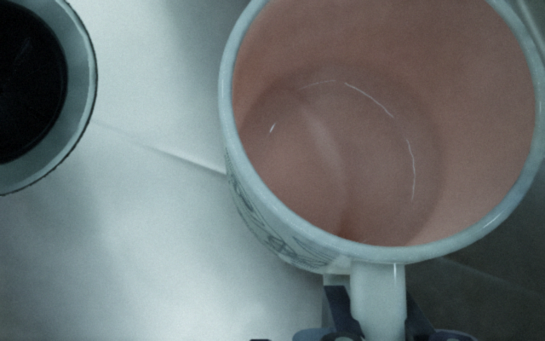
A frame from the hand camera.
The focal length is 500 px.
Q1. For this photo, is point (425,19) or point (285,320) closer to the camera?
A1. Point (425,19).

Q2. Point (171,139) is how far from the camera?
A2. About 25.2 cm.

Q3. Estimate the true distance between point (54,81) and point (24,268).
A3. About 9.9 cm.

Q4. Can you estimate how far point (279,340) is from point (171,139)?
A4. About 11.1 cm.

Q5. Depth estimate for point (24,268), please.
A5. About 24.5 cm.

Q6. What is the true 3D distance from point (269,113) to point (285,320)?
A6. About 9.9 cm.

